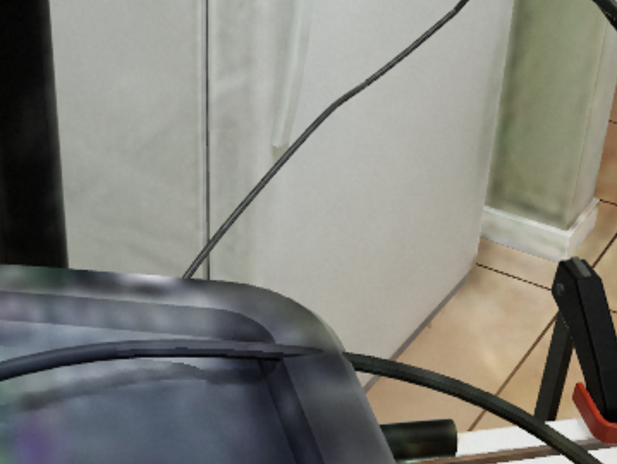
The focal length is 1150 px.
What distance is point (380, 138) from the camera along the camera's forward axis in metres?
1.42

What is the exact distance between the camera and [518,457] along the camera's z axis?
551 mm

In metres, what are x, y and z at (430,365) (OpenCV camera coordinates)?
(0.189, 0.207, 1.782)

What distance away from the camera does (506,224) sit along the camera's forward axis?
2.06 m

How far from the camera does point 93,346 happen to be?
304 mm

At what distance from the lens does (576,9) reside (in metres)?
1.83

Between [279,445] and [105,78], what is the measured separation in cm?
98.7

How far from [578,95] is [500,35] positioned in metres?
0.27

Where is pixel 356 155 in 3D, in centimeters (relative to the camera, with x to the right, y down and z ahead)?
(5.8, -9.2, 137.8)

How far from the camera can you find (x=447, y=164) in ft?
5.46

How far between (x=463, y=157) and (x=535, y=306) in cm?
35.3

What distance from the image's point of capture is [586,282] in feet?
1.89

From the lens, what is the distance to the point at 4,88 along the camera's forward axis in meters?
0.42

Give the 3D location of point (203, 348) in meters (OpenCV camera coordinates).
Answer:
(-0.029, 0.032, 0.314)

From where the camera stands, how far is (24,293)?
1.111 ft
